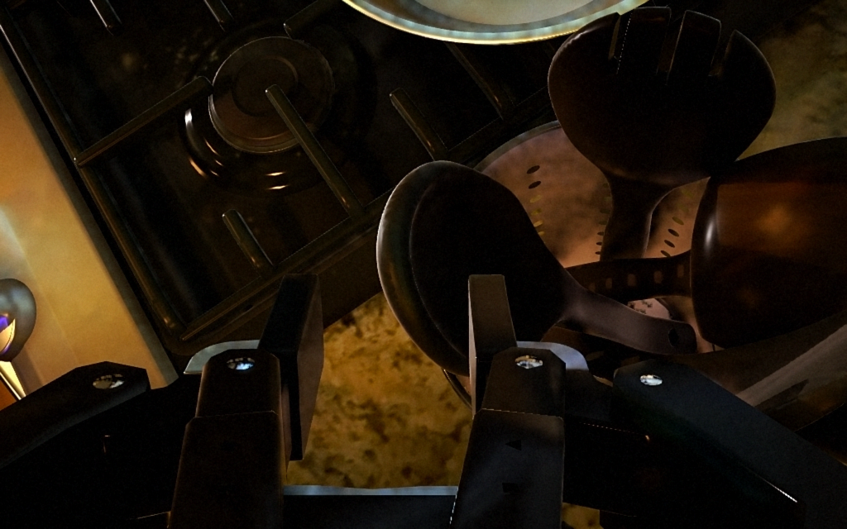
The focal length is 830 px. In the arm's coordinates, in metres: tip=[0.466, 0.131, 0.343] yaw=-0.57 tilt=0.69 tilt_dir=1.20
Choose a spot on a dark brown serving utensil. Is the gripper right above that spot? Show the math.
Dark brown serving utensil: pixel (638, 157)
Spot straight below the gripper: (496, 442)
Error right in the image ≈ 0.063 m
Error up in the image ≈ 0.072 m
Image right, in the arm's axes = (cos(yaw), sin(yaw)) = (cos(-0.57), sin(-0.57)) = (0.842, -0.540)
Image up, in the arm's axes = (-sin(yaw), cos(yaw)) = (0.540, 0.842)
Move = error right × image right + error up × image up = 0.063 × (0.842, -0.540) + 0.072 × (0.540, 0.842) = (0.092, 0.027) m
New position = tip + move = (0.466, 0.131) + (0.092, 0.027) = (0.558, 0.158) m
Distance to move = √(0.092² + 0.027²) = 0.096 m
Lined up (within 0.02 m)? 0.096 ≥ 0.02, so no
